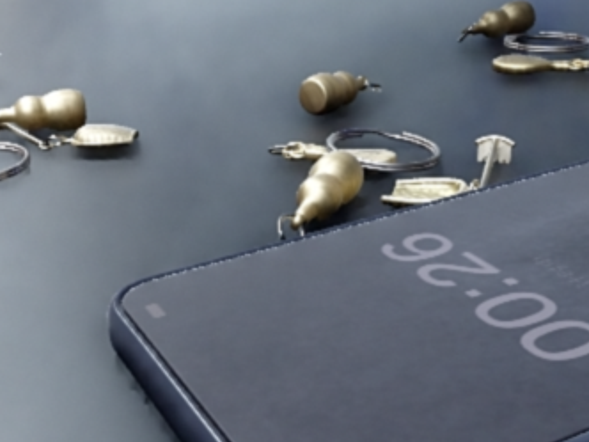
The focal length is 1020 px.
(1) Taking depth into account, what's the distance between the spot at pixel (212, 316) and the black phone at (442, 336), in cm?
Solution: 3.7 centimetres
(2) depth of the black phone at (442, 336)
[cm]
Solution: 15.4 centimetres
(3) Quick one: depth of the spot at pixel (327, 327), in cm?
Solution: 15.8 centimetres
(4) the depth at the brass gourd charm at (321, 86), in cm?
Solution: 27.9 centimetres
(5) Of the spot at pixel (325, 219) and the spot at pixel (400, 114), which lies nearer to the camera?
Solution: the spot at pixel (325, 219)
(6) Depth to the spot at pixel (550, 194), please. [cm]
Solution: 20.2 centimetres
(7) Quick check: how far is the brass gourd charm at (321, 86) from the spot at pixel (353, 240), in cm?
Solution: 10.1 centimetres
